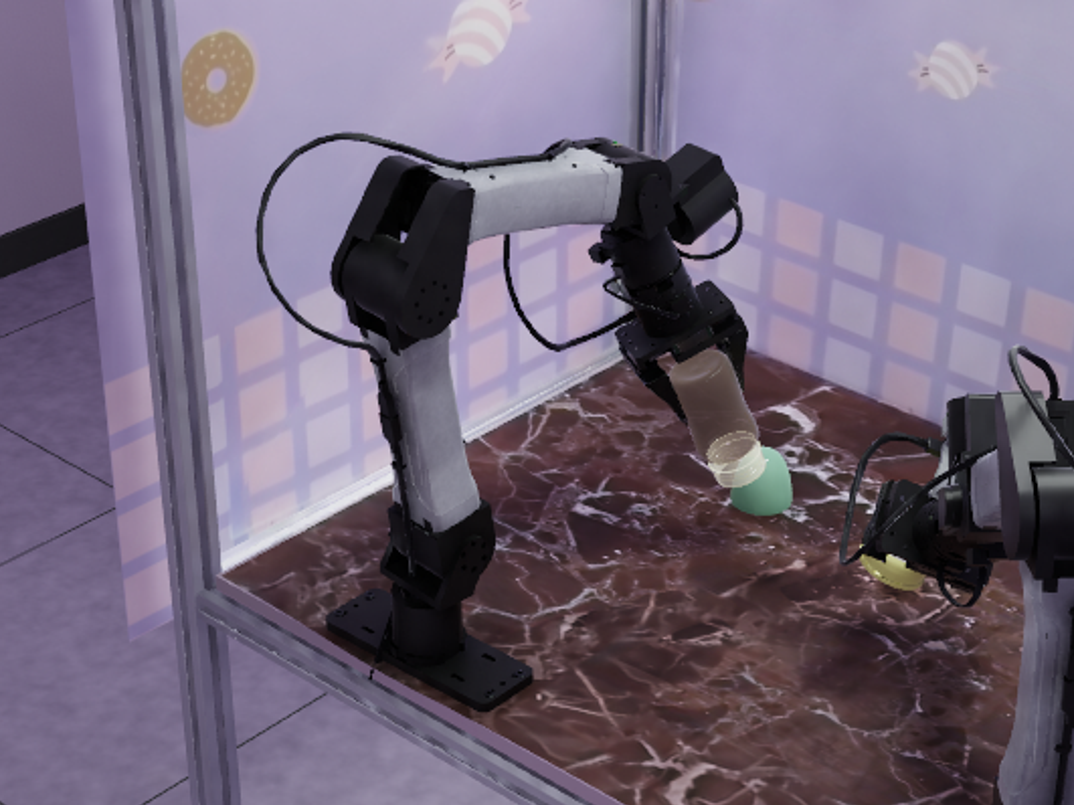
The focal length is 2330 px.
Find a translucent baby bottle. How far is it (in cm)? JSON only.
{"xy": [710, 417], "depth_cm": 212.4}
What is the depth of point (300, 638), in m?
2.140
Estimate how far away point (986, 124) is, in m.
2.270
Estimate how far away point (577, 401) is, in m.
2.469
